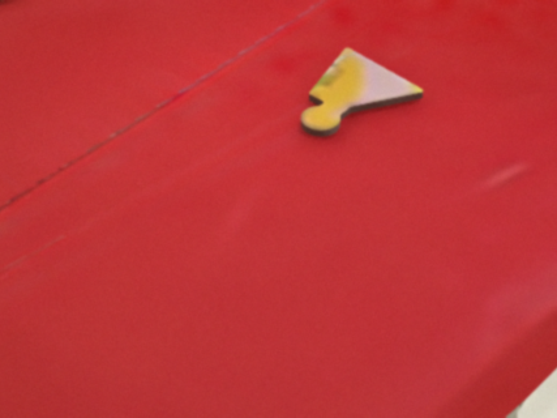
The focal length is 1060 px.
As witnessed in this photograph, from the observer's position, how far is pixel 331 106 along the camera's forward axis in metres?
0.232

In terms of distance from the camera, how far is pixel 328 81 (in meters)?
0.239

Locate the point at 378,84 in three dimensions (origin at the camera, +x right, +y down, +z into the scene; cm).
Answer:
(2.3, -2.8, 23.8)

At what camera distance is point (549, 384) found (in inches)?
4.72

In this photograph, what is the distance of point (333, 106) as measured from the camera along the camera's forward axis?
232 millimetres

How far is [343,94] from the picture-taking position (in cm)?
23.5

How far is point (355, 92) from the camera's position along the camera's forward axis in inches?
9.29

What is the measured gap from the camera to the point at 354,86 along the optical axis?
23.7cm

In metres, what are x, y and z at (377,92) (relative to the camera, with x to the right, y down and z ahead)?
(0.022, -0.026, 0.236)

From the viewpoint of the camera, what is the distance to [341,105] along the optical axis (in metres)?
0.233

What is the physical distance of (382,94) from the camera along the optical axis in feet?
0.772

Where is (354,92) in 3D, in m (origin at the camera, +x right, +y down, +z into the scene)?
(0.017, -0.026, 0.236)

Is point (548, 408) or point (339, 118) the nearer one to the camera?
point (548, 408)

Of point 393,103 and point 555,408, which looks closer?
point 555,408

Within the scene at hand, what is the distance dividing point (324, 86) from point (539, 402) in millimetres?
130

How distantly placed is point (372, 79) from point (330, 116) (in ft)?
0.056

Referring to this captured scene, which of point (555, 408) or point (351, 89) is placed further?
point (351, 89)
